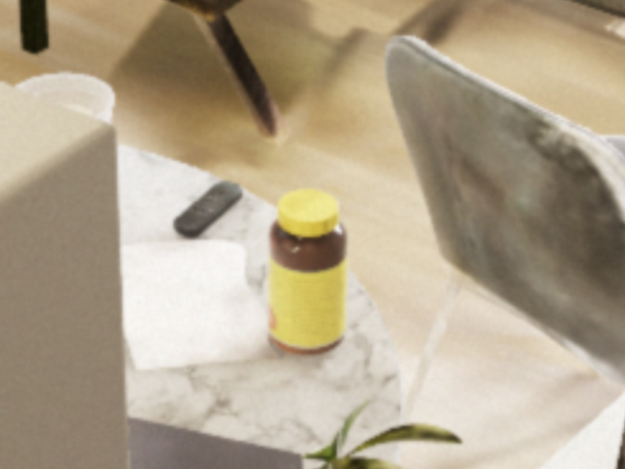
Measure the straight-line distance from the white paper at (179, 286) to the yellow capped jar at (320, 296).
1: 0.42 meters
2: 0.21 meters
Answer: 2: 0.21 meters
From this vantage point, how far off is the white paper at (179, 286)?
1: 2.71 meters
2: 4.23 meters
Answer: 1: 2.71 meters
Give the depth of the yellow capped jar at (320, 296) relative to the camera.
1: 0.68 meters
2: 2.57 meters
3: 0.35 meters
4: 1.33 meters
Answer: 2: 2.57 meters
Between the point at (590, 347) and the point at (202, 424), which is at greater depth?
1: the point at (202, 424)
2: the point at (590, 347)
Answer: 2: the point at (590, 347)
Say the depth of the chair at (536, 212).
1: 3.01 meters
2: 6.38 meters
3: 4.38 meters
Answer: 1: 3.01 meters
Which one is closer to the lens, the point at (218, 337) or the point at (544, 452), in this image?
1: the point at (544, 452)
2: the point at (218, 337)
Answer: 2: the point at (218, 337)
